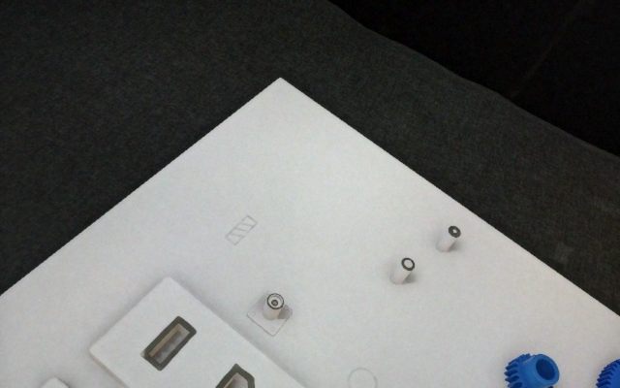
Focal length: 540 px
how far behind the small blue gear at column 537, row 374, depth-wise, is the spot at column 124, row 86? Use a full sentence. The distance from the camera to the spot at column 124, row 86 minus the distance to the small blue gear at column 537, row 374 comes out to 7.7 cm.
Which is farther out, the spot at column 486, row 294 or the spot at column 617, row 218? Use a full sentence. Of the spot at column 486, row 294 and the spot at column 617, row 218, the one farther from the camera is the spot at column 617, row 218.
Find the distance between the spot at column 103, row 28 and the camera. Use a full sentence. From the lens, the spot at column 103, row 28 is about 36.9 cm away.
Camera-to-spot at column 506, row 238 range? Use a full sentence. The z-distance from the camera to the spot at column 506, row 238 is 33.9 cm.
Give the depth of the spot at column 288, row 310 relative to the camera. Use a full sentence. Measured from the camera, the spot at column 288, row 310 is 27.7 cm away.
